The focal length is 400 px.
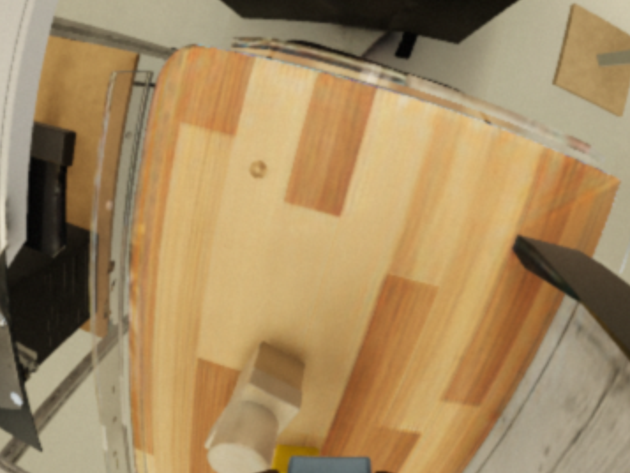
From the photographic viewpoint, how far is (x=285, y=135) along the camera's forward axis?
0.18 meters

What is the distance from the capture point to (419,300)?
0.670ft

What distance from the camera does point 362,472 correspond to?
0.12 m

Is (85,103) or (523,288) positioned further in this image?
(85,103)

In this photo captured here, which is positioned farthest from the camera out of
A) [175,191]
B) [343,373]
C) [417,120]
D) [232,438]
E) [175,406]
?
[175,406]

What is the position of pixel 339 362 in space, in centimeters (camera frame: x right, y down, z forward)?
(1.3, 7.2, 22.0)

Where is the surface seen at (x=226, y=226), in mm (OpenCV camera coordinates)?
(-45, -5, 200)

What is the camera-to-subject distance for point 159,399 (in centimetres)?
24.3

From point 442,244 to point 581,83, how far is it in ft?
2.23

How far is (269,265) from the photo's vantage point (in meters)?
0.20

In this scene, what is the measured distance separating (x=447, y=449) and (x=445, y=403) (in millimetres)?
46

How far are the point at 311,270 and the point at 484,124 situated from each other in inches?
4.46

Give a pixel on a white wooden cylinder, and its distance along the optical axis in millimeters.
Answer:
(253, 438), 156 millimeters

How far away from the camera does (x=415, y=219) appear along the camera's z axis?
0.19 m

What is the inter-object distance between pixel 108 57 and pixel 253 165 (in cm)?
51.0

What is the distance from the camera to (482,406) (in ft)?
0.74

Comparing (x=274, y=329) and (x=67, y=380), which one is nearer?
(x=274, y=329)

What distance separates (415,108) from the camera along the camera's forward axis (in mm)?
174
